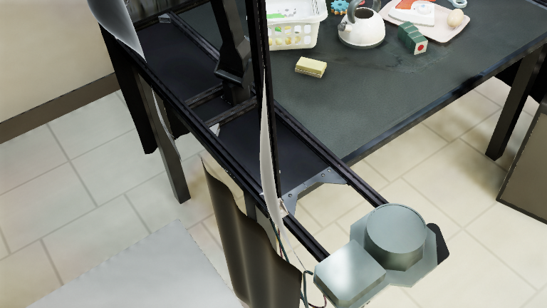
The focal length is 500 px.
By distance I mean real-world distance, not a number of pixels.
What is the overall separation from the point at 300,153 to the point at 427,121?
50.08 inches

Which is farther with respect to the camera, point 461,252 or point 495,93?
point 495,93

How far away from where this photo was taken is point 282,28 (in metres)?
1.266

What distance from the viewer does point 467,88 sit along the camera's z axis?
1210 mm

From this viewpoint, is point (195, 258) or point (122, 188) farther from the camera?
point (122, 188)

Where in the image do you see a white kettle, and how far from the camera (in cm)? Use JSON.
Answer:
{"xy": [355, 33], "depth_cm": 129.9}

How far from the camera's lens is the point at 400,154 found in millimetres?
2073

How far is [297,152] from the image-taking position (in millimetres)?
1092

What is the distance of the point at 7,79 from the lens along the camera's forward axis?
2092mm

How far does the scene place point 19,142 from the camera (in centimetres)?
223.7

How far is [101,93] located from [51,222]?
2.374ft

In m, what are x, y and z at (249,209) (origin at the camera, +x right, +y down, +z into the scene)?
(-0.056, 0.132, 1.178)

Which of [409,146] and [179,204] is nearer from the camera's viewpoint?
[179,204]

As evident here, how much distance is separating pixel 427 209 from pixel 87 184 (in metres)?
1.365

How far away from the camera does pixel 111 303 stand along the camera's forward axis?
916 millimetres

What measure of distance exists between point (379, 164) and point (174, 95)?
1088mm

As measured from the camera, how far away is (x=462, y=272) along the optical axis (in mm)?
1703

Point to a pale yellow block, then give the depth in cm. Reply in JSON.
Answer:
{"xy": [317, 68], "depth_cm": 123.8}

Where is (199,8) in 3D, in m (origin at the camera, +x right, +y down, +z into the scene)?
(-0.224, -0.436, 1.496)
